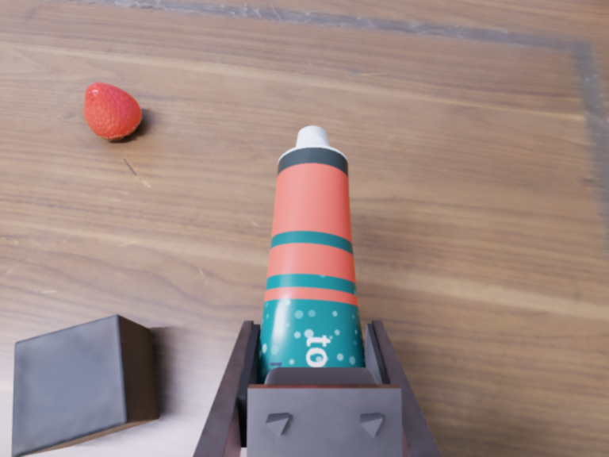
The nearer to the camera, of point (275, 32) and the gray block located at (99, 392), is the gray block located at (99, 392).
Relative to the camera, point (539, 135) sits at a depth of 12.4 inches.
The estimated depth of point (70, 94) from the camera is 13.1 inches.
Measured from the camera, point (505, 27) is 14.6 inches away.
